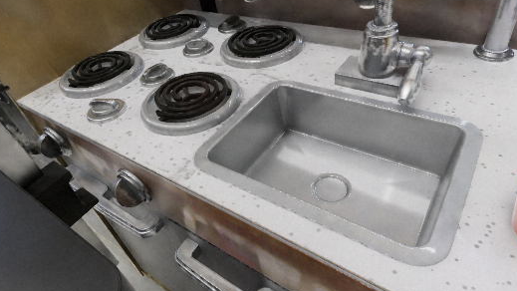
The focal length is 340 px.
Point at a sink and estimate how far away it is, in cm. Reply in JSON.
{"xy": [288, 130], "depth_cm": 48.3}
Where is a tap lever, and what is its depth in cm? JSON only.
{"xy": [414, 77], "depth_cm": 35.5}
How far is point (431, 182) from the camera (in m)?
0.38
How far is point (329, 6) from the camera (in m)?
0.55
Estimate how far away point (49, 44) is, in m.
0.54
